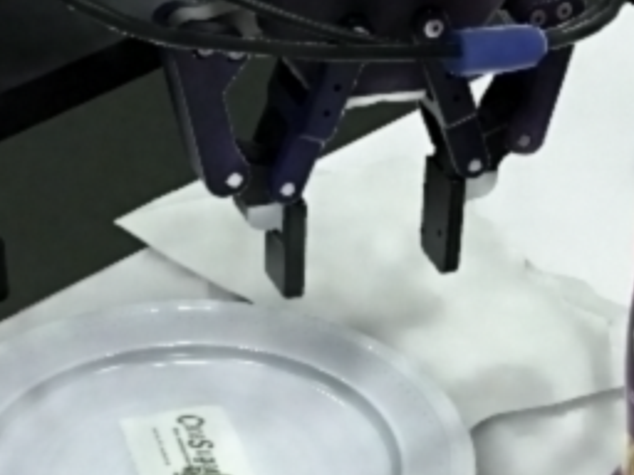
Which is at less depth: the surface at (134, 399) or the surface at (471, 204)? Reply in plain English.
It looks like the surface at (134, 399) is nearer.
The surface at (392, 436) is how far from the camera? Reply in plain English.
About 60.0 cm.
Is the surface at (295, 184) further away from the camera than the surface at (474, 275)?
no
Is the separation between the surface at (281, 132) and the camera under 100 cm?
yes
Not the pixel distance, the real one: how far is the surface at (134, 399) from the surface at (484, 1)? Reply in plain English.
Approximately 19.2 cm.
